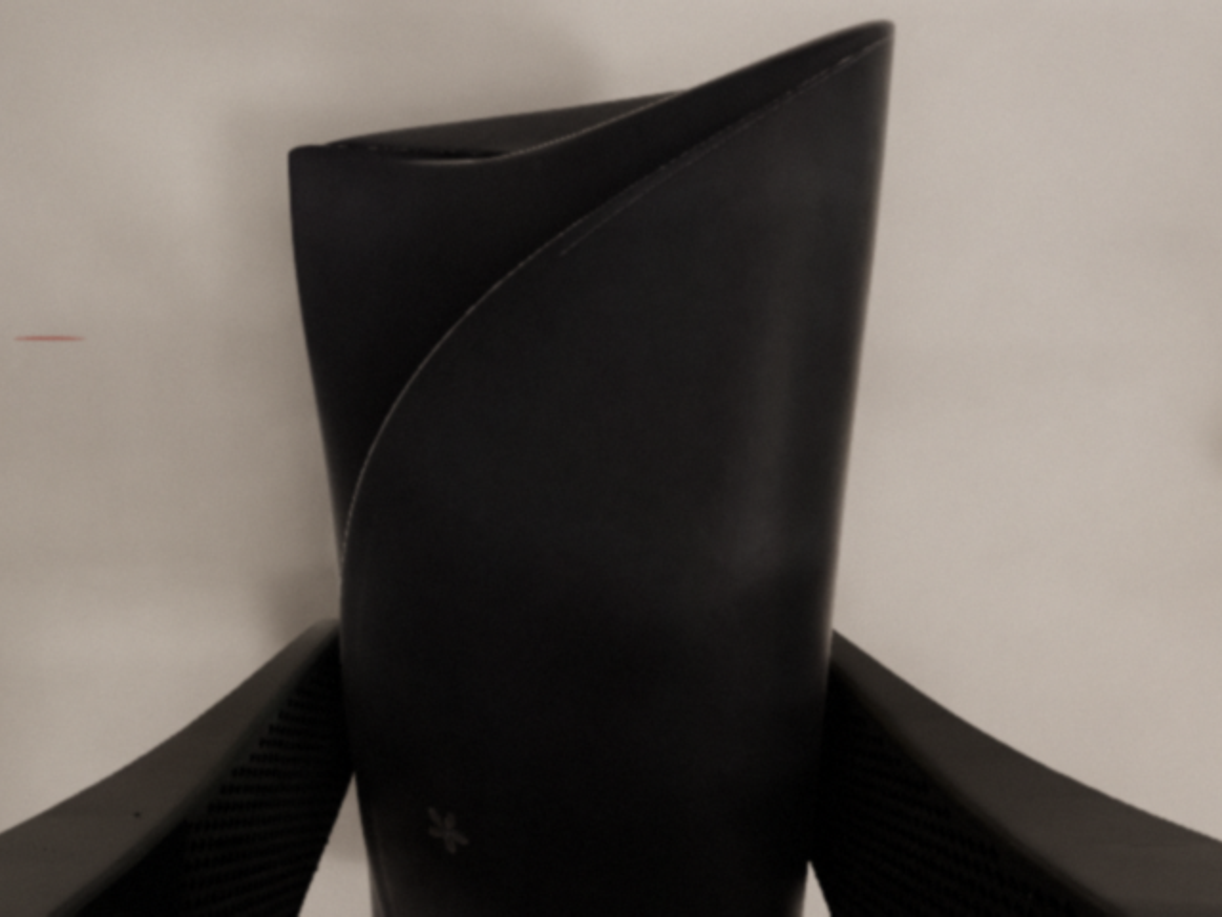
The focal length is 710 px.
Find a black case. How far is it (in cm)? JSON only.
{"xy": [592, 423], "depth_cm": 7.0}
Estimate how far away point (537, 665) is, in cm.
7.7
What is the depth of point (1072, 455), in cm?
14.5
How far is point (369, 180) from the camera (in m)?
0.092
